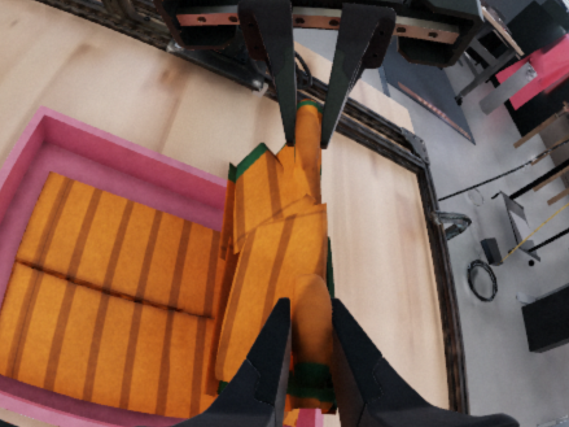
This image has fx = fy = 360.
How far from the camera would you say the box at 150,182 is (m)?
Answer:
About 0.308 metres from the camera.
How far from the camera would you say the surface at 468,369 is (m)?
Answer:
About 1.663 metres from the camera.
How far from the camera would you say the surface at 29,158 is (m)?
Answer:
About 0.243 metres from the camera.
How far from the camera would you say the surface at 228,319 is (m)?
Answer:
About 0.169 metres from the camera.
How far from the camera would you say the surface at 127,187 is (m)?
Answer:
About 0.295 metres from the camera.
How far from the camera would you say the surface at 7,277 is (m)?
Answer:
About 0.207 metres from the camera.
